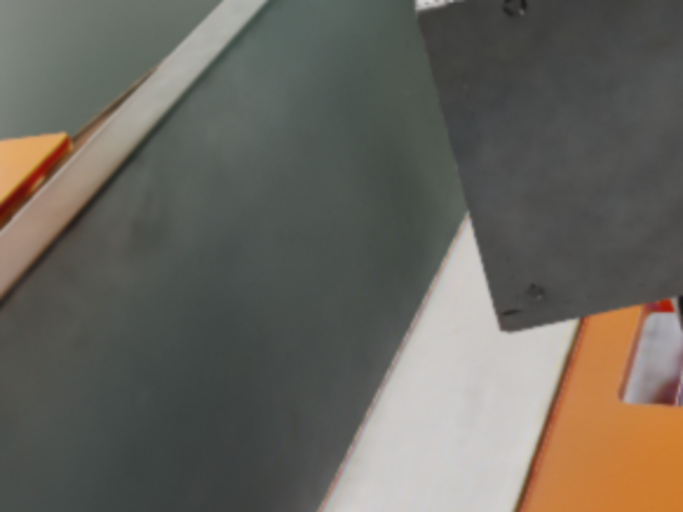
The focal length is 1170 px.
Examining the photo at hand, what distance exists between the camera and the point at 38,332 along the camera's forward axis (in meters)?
0.442

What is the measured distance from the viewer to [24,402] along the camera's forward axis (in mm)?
435

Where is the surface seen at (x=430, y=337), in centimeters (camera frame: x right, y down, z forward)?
(3.7, 3.3, 47.6)

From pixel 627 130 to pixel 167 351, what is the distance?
1.019 ft

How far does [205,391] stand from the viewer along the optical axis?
0.537 m

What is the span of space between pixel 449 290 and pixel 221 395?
0.124 m

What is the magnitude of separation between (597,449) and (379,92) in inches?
13.76

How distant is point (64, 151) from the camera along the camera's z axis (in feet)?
2.310

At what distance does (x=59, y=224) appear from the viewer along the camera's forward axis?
45.9cm

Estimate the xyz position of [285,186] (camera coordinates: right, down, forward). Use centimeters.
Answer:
(-2.8, -3.5, 60.2)

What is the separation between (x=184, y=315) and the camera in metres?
0.523

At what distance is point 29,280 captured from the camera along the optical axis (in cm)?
43.8

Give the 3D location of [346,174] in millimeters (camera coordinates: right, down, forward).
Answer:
(3, -45, 662)

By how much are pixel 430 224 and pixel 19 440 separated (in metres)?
0.391

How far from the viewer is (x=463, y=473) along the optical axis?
1.340 ft

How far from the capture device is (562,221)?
0.828 ft
